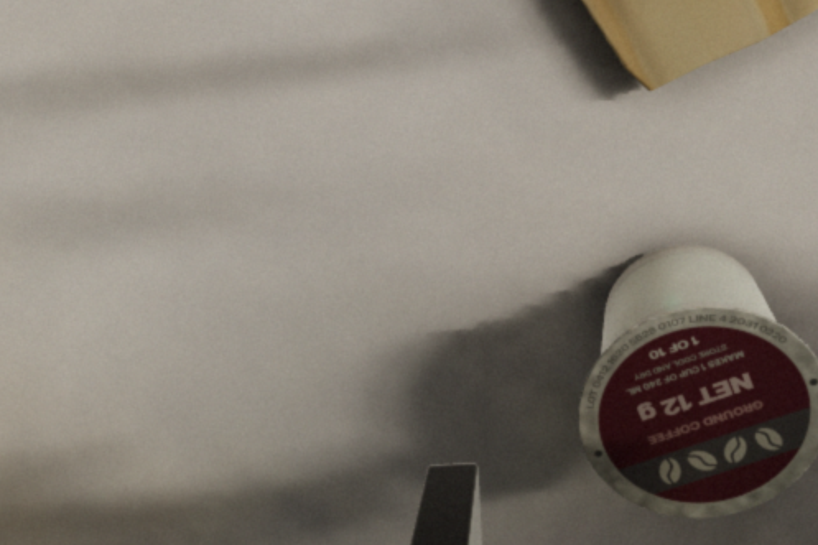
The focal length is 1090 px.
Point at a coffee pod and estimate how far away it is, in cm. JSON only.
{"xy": [706, 372], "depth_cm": 21.2}
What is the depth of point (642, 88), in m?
0.232
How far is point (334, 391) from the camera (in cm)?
27.1
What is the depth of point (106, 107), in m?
0.239
